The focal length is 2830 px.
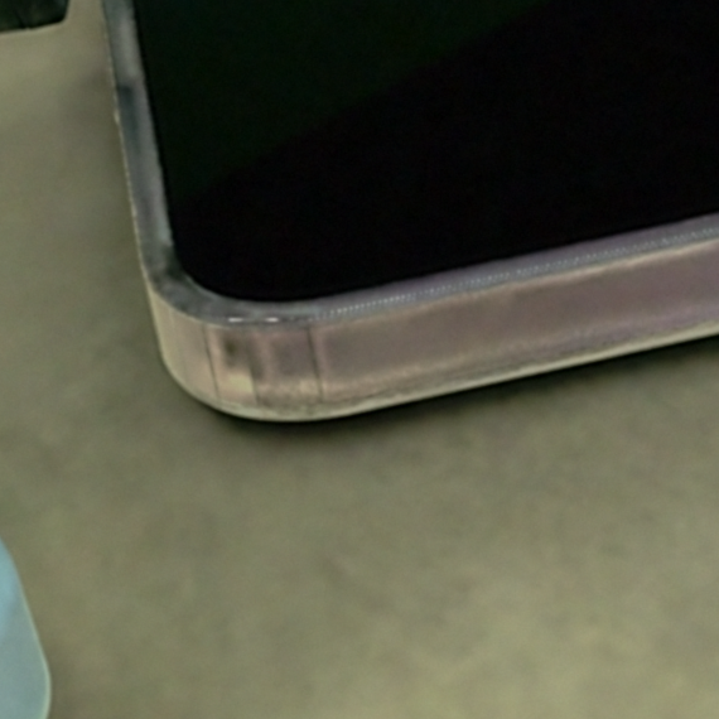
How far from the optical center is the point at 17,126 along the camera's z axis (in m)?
0.292

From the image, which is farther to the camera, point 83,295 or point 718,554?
point 83,295

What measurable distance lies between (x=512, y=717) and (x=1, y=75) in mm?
117

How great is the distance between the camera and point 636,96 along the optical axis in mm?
255

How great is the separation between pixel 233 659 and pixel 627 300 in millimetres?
45

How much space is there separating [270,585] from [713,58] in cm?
6.8

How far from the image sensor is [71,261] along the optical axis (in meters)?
0.271

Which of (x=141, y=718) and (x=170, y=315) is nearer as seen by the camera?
(x=141, y=718)

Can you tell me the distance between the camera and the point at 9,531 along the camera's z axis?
0.239 m

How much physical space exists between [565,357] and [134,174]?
0.044m

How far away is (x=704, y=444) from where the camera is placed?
0.766 feet

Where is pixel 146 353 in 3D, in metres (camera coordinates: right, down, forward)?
(-0.019, -0.001, 0.257)

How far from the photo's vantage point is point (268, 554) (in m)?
0.232

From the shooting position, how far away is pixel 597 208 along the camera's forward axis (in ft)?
0.792

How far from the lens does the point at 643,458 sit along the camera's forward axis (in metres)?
0.233

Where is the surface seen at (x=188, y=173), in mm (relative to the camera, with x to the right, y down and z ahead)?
(-15, -17, 256)

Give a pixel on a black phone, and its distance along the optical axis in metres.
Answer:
[411,70], 0.265 metres

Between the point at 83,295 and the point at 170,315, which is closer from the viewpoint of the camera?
the point at 170,315
